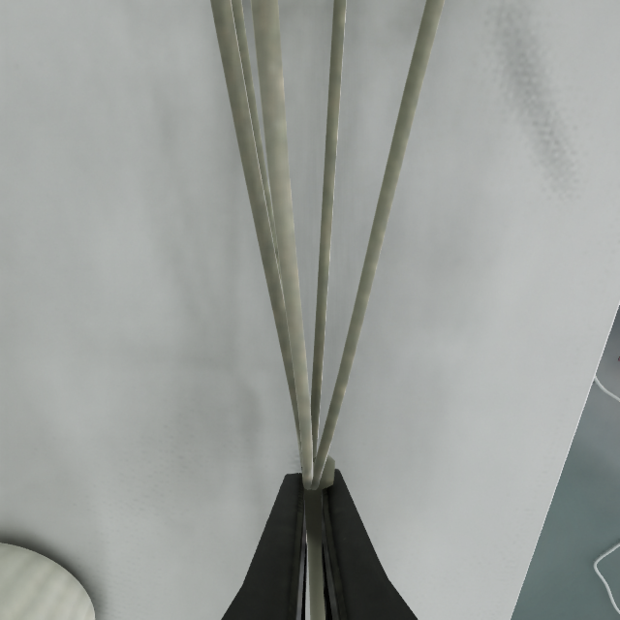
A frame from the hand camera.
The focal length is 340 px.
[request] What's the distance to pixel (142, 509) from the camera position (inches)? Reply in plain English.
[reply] The range from the camera to pixel (142, 509) is 5.4 in.
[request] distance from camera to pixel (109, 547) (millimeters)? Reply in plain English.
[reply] Pixel (109, 547) lies at roughly 144 mm from the camera.
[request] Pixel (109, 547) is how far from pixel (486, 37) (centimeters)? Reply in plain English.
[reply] The direct distance between pixel (486, 37) and pixel (109, 547) works out to 22.5 cm.
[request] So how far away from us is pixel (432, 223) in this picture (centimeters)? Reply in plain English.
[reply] Looking through the camera, pixel (432, 223) is about 10.8 cm away.
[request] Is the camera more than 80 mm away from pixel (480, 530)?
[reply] Yes.
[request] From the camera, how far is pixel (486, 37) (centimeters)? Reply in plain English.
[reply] The range from the camera to pixel (486, 37) is 9.4 cm.
